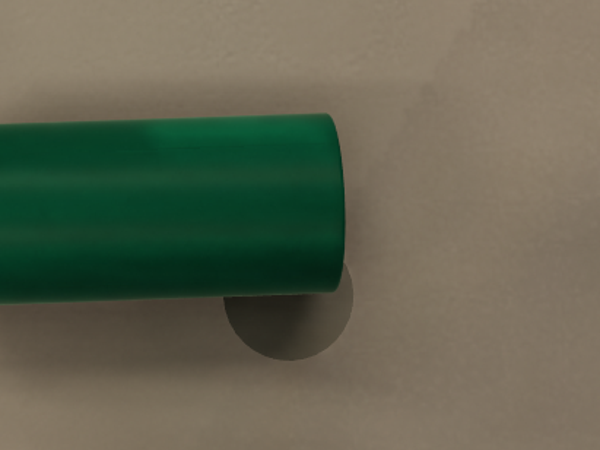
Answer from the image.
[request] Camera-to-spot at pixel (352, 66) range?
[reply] 21.2 cm or so.
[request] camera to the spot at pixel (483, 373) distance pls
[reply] The spot at pixel (483, 373) sits about 21.2 cm away.
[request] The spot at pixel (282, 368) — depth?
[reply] 20.8 cm from the camera.
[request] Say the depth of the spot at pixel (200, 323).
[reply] Roughly 20.6 cm from the viewpoint.
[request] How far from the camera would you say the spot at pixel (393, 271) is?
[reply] It's 21.1 cm away.
